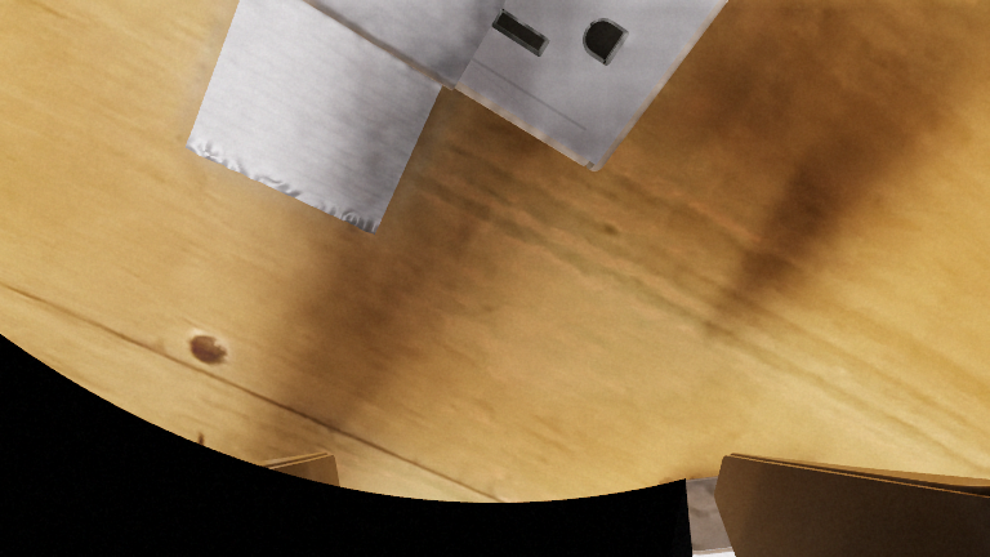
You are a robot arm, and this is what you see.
need to line up on the spot at pixel column 166, row 141, how much each way
Left by 79 mm, up by 50 mm
need to line up on the spot at pixel column 270, row 148, how much each way
Left by 57 mm, up by 49 mm
Lateral offset direction of the spot at pixel column 681, row 342 relative to the TCP: left or right?
Right
please estimate depth for the spot at pixel column 681, row 342
172 mm
how far ahead of the gripper tips is the spot at pixel column 270, row 148 along its axis
49 mm
Please estimate how far the spot at pixel column 166, row 141 lies ahead of the gripper tips along its pointing axis.
50 mm
